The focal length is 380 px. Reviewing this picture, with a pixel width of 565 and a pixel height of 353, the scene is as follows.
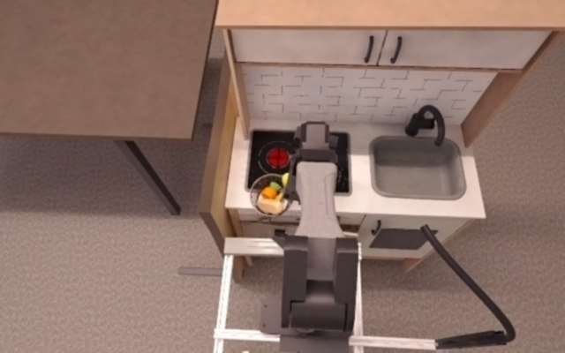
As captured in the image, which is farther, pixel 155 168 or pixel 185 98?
pixel 155 168

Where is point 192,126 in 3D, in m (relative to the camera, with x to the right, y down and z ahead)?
(-0.258, -0.142, 1.080)

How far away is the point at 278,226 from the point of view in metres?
1.073

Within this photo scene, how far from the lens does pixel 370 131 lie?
106.3 centimetres

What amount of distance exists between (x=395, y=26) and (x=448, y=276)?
122.0 centimetres

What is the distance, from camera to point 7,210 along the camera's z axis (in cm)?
171.0

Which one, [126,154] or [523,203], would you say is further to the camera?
[523,203]

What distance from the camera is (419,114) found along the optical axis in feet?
3.208

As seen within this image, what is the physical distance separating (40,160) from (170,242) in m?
0.797

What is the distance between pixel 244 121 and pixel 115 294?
3.333 ft

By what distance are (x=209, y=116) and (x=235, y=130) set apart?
2.936 feet

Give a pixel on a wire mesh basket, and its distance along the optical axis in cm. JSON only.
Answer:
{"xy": [283, 202], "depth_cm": 96.8}

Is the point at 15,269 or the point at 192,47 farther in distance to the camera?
the point at 15,269

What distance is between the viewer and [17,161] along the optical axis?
5.975ft

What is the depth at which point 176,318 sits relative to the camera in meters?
1.496

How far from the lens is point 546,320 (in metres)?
1.470

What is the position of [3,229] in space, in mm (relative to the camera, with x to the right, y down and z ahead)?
(-1232, 232, 1672)

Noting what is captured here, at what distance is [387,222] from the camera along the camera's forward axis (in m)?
1.034
